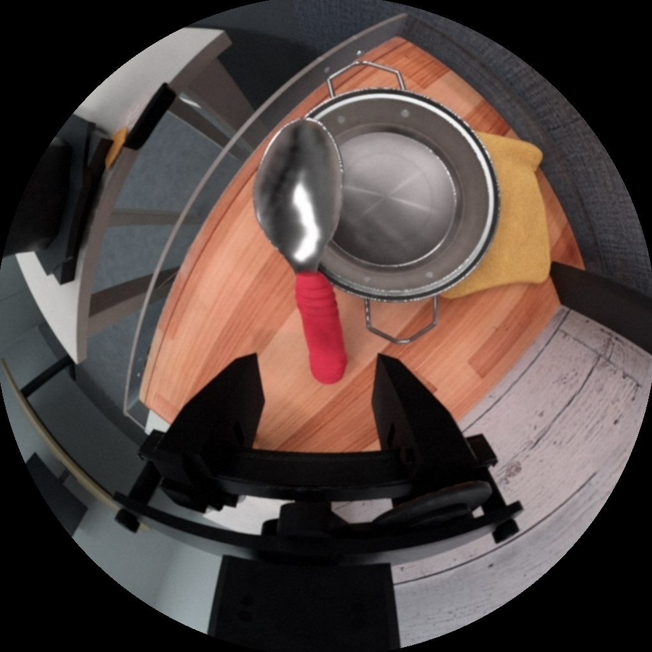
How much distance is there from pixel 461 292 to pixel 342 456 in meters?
0.118

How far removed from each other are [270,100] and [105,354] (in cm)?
183.8

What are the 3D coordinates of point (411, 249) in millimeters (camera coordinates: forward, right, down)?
(115, 47, -42)

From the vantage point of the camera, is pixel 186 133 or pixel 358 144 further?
pixel 186 133

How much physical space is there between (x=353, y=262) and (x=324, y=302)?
0.042 m

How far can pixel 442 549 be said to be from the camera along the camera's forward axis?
2.9cm

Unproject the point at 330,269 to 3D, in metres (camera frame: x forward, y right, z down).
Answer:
(0.100, 0.002, -0.026)

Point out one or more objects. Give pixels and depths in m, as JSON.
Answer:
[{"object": "metal pot", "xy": [398, 169], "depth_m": 0.097}, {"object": "spoon", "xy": [311, 214], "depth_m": 0.076}]

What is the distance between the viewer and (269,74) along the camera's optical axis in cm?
20.1

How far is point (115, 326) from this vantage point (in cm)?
97.2

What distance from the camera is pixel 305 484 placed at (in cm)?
4.2

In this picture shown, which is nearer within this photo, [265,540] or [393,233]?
[265,540]

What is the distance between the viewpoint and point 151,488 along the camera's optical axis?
0.119 feet

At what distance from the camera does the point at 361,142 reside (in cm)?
9.4

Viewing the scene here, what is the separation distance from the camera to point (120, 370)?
3.583ft

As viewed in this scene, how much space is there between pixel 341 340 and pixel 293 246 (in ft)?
0.173

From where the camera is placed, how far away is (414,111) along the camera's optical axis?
65 mm

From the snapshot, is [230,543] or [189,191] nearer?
[230,543]
